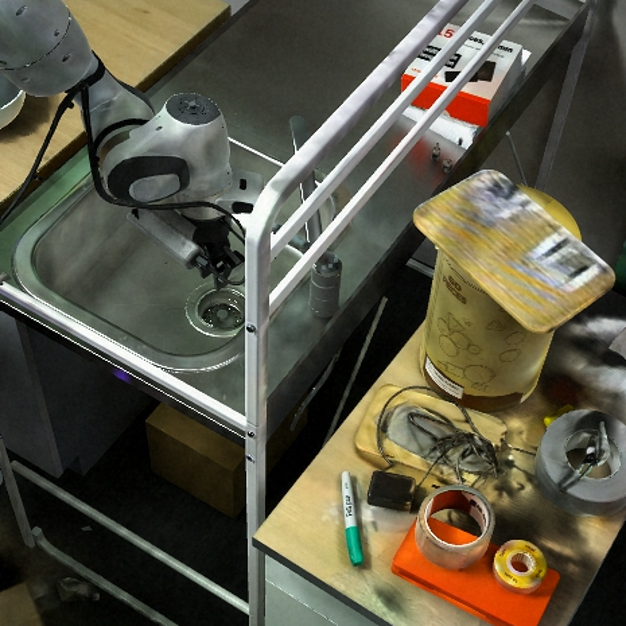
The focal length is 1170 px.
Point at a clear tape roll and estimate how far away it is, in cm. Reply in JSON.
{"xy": [435, 545], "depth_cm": 143.1}
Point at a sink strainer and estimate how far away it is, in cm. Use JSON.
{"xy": [220, 317], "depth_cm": 189.9}
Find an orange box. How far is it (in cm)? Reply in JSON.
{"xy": [466, 594], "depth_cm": 144.9}
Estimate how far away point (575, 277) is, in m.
1.434
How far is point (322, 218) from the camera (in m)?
1.915
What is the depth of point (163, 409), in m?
2.406
